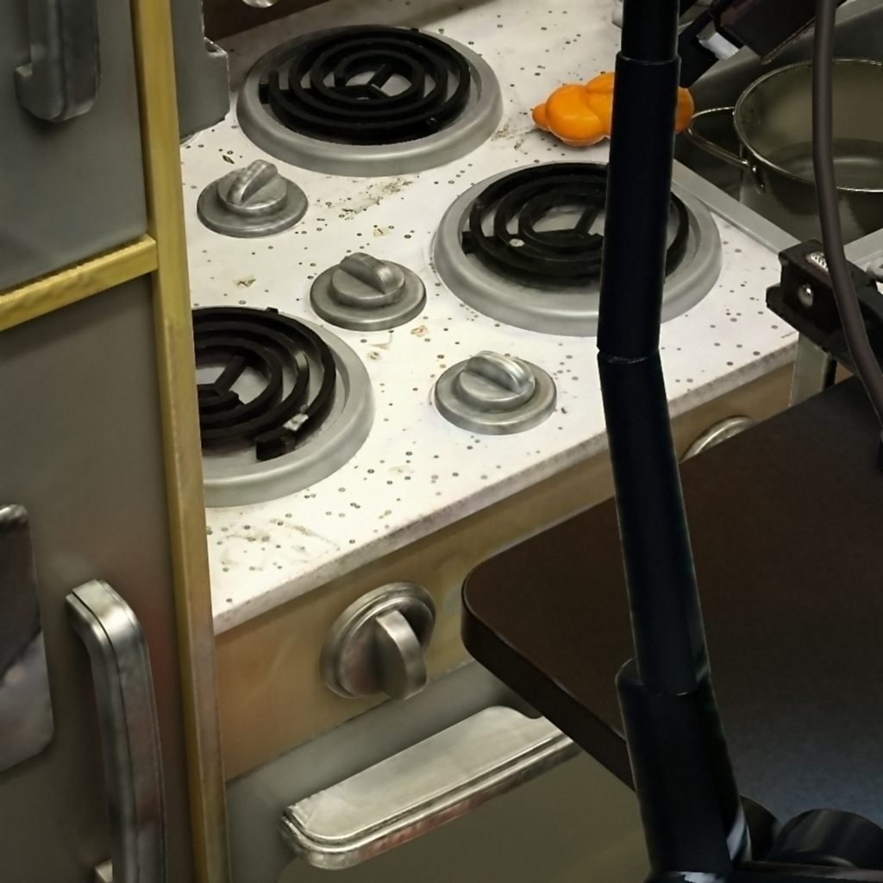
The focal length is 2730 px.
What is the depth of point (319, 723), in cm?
116.5
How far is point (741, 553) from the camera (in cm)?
89.8
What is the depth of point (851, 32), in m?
1.463
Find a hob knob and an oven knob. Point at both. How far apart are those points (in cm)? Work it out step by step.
Hob knob: pixel (514, 378), depth ≈ 117.6 cm
Oven knob: pixel (393, 638), depth ≈ 112.5 cm
Gap across the image ≈ 12.0 cm
Depth gap = 117.6 - 112.5 = 5.1 cm
Distance = √(gap across the image² + depth gap²) = √(12.0² + 5.1²) = 13.0 cm
